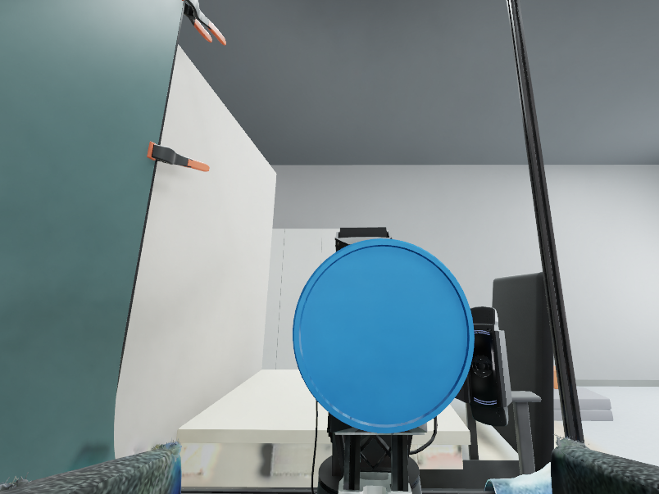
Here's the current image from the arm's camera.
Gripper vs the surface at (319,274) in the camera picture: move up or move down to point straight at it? up
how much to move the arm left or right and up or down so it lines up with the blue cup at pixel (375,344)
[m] right: 0.003; up: 0.008
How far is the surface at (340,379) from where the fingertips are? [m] 0.046
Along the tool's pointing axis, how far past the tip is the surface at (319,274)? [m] 0.051
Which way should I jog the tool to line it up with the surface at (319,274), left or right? left
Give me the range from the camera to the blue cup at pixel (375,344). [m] 0.106
